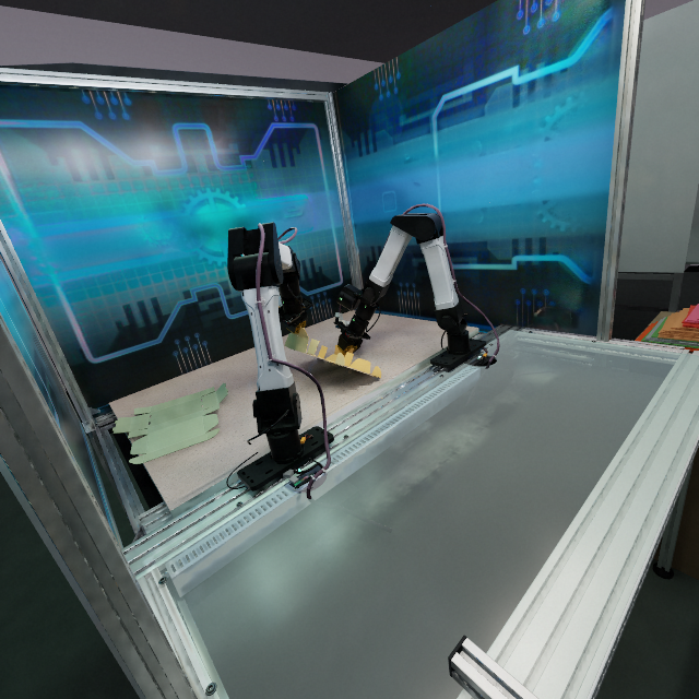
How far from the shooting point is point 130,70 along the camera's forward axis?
3.431 feet

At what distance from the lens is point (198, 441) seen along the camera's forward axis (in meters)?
0.890

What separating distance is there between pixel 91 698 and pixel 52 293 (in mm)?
1211

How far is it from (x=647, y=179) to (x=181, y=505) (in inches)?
87.20

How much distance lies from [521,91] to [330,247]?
35.95 inches

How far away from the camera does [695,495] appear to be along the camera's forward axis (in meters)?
1.061

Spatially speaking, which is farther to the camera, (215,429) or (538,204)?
(538,204)

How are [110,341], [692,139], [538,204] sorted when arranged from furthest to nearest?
[692,139], [110,341], [538,204]

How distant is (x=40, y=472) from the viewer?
25.4 cm

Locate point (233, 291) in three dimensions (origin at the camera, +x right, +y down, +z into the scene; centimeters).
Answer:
(-45.5, -22.8, 143.2)

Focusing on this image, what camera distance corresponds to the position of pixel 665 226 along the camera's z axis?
1679 mm

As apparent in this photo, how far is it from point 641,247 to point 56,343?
2.424 meters

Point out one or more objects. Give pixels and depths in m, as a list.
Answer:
- yellow cardboard box (339,357): 0.979 m
- green cardboard box (162,440): 0.923 m

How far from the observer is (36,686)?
1148mm

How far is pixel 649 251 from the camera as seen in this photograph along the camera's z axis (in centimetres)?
175.4

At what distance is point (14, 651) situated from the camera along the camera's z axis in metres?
1.263

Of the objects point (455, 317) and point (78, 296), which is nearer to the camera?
point (455, 317)

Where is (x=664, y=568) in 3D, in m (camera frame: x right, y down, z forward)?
(0.998, 0.694, 1.161)
